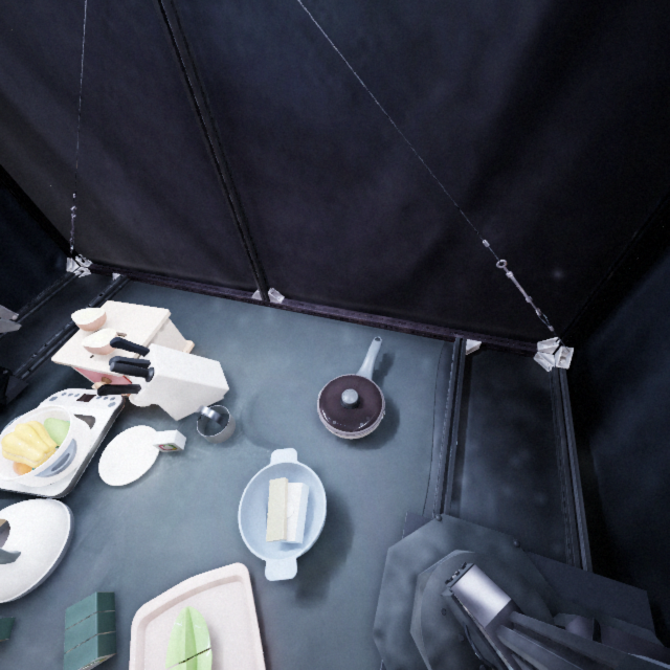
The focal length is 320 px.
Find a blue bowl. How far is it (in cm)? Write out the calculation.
Location: (250, 526)
Edges: (244, 491), (318, 537)
Size in pixels = √((318 - 244)² + (537 - 491)²) = 87 px
Real size ≈ 11.9 cm
Distance from the camera = focal length · real size / size in pixels = 320 · 11.9 / 87 = 43.8 cm
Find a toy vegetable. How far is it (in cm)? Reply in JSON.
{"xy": [27, 437], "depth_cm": 45.6}
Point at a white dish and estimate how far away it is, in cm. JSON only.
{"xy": [124, 464], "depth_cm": 52.8}
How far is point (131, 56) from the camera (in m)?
0.437
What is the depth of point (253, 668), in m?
0.364
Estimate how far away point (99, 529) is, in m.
0.472
